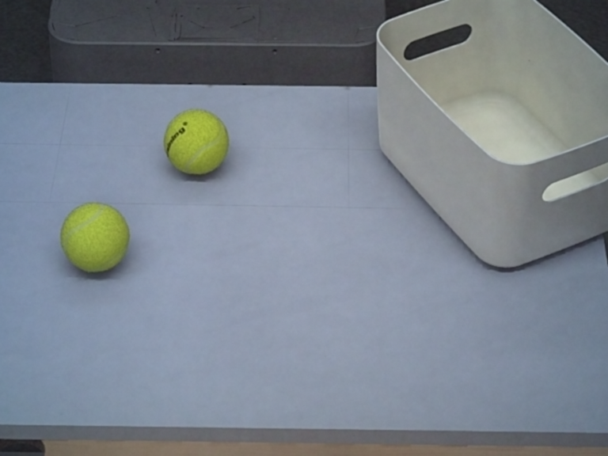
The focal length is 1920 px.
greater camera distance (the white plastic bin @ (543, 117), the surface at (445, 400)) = white plastic bin @ (543, 117)
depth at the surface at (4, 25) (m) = 3.23
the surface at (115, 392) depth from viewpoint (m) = 1.75
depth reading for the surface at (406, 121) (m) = 1.90
